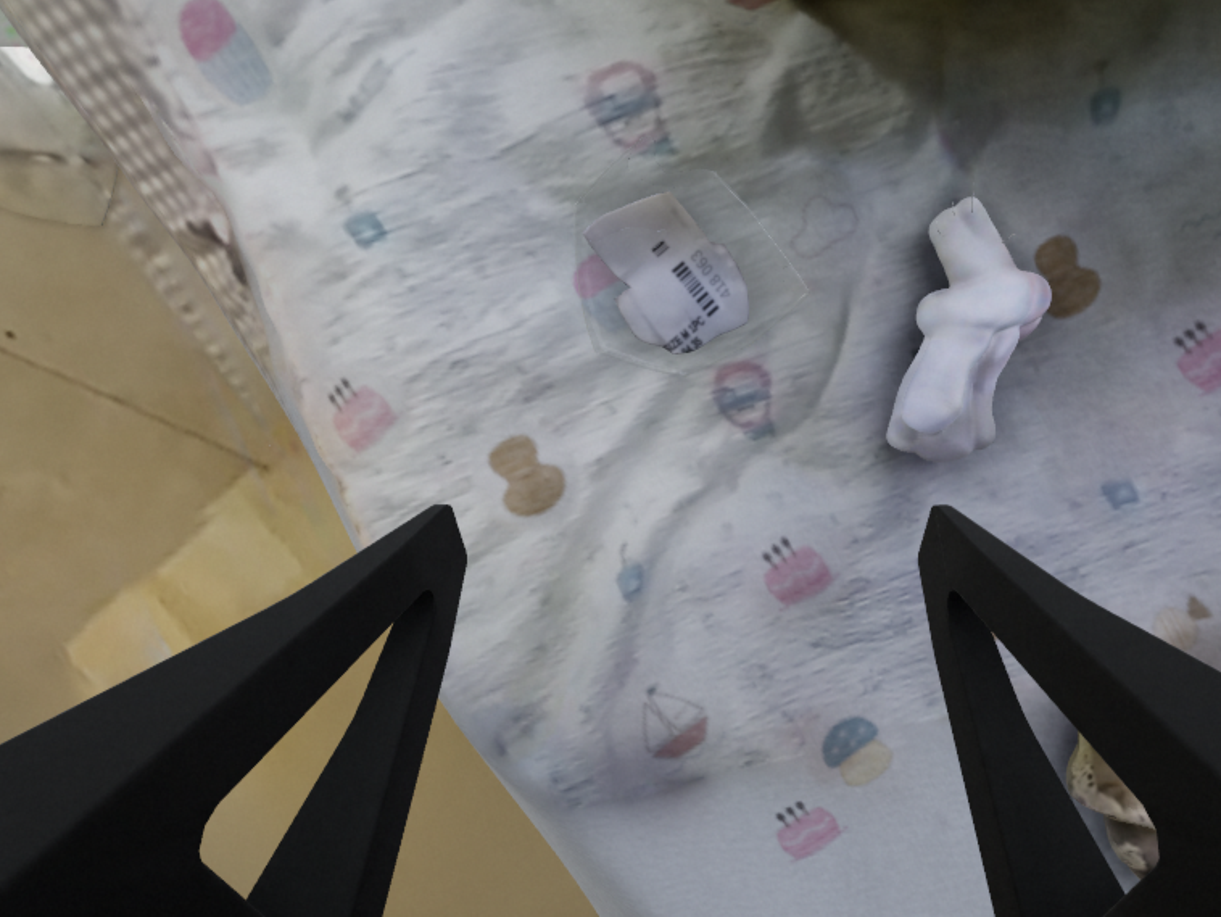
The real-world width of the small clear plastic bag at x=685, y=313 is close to 0.062m.
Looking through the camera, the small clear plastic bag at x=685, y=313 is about 0.200m away.
